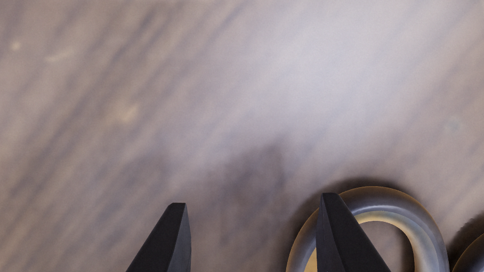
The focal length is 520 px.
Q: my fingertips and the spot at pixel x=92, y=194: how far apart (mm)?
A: Approximately 50 millimetres
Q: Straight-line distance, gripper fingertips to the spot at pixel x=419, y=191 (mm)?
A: Approximately 52 millimetres
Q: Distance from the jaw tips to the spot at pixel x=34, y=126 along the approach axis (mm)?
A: Approximately 30 millimetres
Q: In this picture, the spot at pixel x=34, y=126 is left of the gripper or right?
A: Left
